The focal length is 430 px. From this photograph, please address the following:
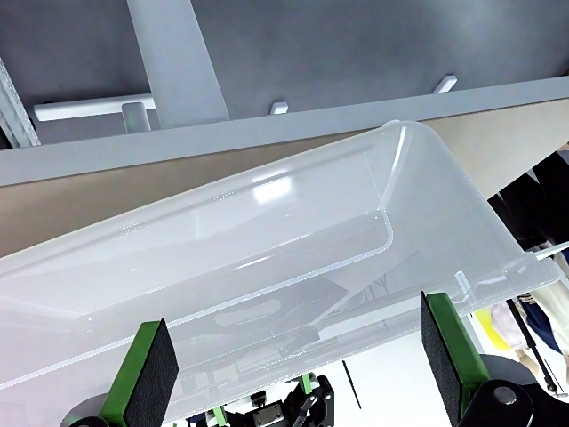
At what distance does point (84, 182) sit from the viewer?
0.645ft

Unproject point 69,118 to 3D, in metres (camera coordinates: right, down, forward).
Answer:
(-0.706, -0.312, 1.445)

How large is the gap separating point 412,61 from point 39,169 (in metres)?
1.806

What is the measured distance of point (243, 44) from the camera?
138.4cm

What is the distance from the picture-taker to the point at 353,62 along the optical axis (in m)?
1.649

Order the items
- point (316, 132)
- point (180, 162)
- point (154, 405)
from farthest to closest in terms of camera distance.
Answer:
point (316, 132) > point (180, 162) > point (154, 405)

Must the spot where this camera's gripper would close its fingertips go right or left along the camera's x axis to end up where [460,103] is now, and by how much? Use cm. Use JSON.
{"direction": "right", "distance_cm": 10.5}

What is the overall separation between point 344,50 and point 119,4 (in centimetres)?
78.2

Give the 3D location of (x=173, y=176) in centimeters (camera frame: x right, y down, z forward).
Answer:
(-5.5, -1.8, 21.7)

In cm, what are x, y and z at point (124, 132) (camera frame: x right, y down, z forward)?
(-58.4, -29.7, 159.4)

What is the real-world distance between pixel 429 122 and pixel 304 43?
1.323 m

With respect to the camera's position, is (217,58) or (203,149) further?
(217,58)

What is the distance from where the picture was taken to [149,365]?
129 mm

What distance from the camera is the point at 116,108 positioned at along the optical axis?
141.2cm

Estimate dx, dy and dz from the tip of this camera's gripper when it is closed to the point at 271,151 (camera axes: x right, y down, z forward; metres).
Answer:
(-0.011, -0.066, 0.068)

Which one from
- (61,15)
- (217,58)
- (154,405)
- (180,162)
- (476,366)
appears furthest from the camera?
(217,58)

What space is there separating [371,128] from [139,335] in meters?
0.163

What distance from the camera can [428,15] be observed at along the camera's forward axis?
1540 mm

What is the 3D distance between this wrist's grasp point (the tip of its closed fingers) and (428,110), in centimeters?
16.0

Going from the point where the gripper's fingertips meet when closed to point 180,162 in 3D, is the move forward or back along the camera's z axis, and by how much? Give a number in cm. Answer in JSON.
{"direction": "forward", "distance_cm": 5.0}

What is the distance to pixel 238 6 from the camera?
124.7 cm

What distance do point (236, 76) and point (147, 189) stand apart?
54.34 inches

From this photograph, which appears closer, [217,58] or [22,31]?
[22,31]

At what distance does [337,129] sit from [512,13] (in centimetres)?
185.5

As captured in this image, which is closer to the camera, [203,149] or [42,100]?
[203,149]

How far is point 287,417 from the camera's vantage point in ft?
1.553

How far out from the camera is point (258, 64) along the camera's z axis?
149.2 centimetres
